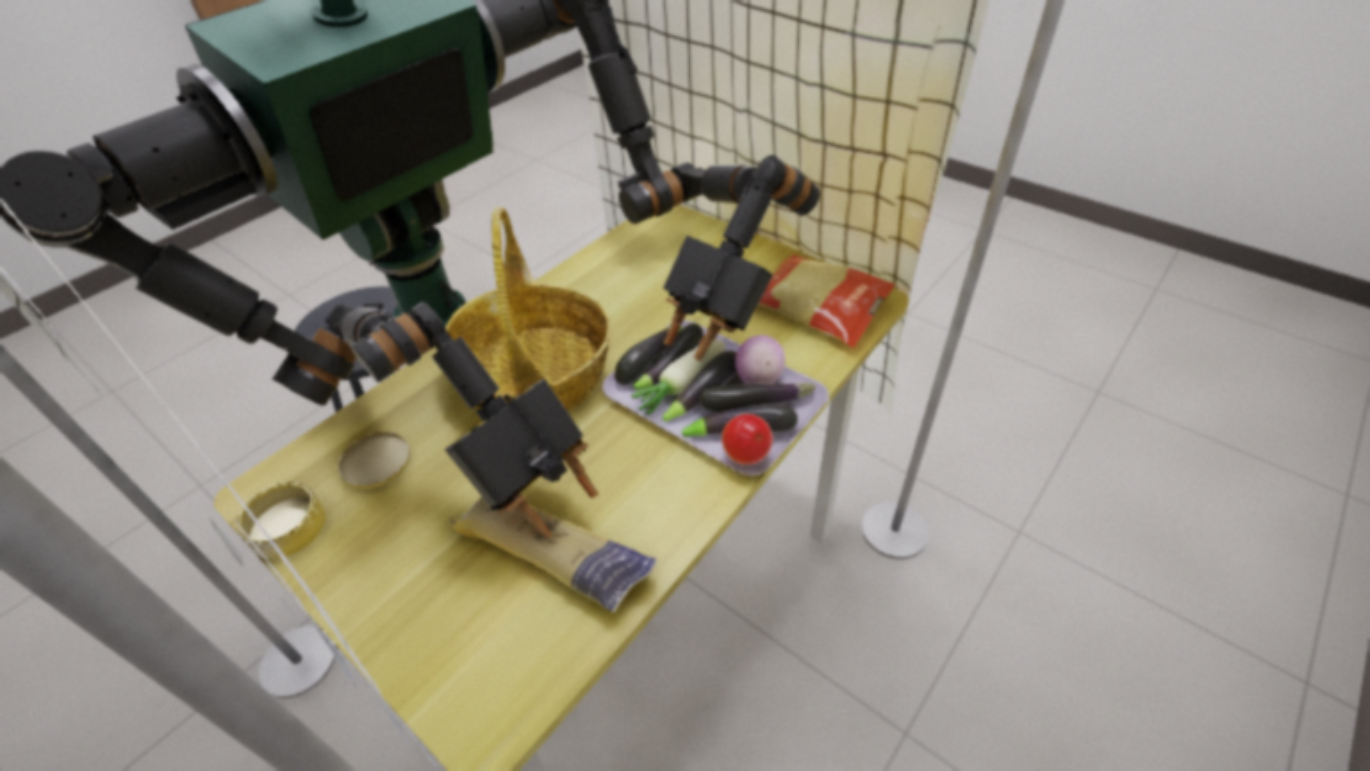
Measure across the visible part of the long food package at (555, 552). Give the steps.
Actual span: about 24.0 cm
Opposite edges: (463, 514), (634, 585)
Apparent span = sqrt((634 - 463)^2 + (585 - 514)^2) = 185 px
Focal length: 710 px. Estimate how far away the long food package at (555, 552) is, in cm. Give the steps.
Distance from the camera = focal length * actual span / apparent span = 710 * 24.0 / 185 = 92.1 cm
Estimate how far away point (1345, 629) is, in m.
1.56
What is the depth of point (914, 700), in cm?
148.7
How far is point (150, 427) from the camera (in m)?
2.12
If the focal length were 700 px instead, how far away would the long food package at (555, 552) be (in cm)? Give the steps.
Distance from the camera = focal length * actual span / apparent span = 700 * 24.0 / 185 = 90.8 cm
